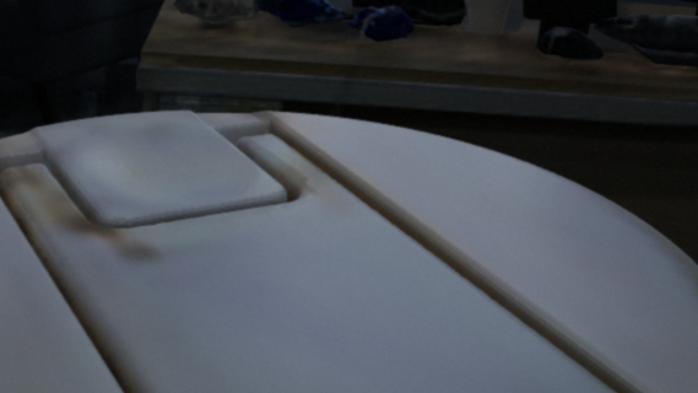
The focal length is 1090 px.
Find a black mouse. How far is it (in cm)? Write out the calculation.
Pixel: (569, 41)
Opposite edges: (542, 38), (600, 48)
Apparent span = √((600 - 542)² + (48 - 38)²) = 59 px
True span ≈ 8.0 cm
Depth = focal length · true span / apparent span = 1090 · 8.0 / 59 = 147.8 cm
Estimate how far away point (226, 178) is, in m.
0.074
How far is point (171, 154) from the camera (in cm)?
7.9
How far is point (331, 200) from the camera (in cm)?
7.1
